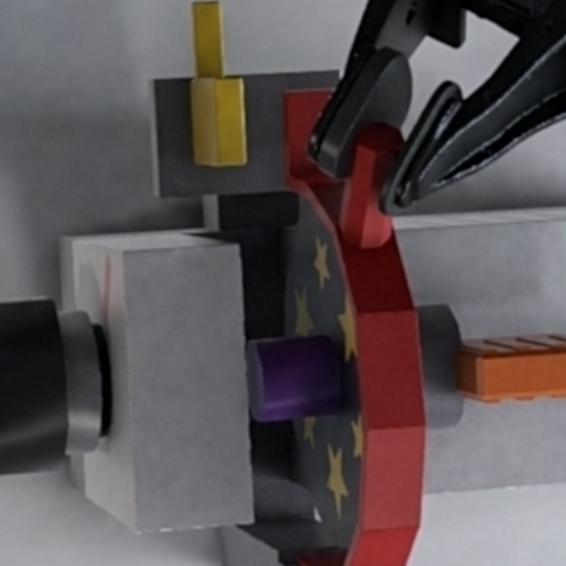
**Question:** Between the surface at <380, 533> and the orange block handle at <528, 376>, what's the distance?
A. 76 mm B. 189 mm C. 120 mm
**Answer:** A.

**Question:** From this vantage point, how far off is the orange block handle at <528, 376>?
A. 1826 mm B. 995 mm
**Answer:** B.

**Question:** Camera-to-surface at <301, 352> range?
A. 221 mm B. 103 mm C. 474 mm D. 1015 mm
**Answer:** D.

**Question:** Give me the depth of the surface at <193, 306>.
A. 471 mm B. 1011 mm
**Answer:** B.

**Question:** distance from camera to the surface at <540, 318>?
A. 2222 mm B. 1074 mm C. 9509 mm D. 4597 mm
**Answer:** B.

